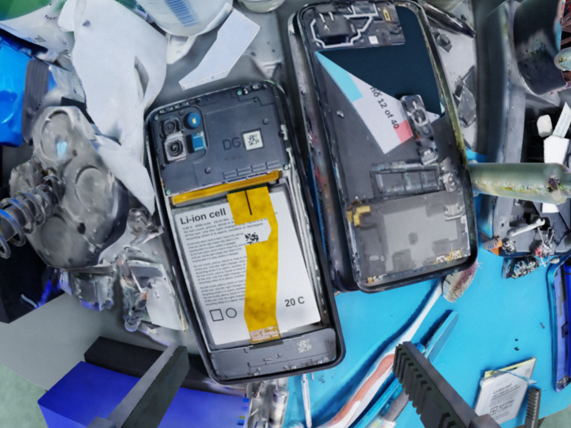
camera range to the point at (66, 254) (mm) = 148
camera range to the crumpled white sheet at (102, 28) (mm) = 120
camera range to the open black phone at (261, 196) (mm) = 157
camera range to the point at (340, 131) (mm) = 153
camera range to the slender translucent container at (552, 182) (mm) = 88
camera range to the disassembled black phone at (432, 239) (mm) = 157
